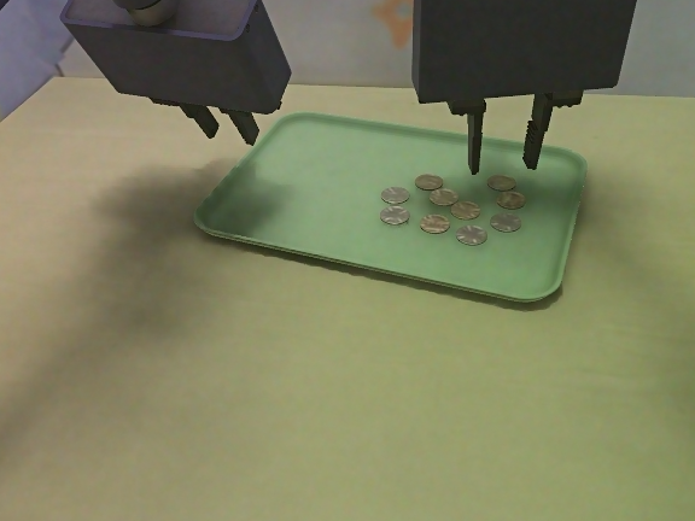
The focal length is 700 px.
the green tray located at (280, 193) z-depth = 60 cm.
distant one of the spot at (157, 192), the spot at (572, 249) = The spot at (157, 192).
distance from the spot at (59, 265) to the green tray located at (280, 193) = 19 cm.
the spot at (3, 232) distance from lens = 58 cm.
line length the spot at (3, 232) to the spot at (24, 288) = 9 cm.
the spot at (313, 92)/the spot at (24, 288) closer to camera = The spot at (24, 288).
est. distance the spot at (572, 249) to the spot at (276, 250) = 22 cm.
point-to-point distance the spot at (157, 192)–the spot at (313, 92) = 22 cm.
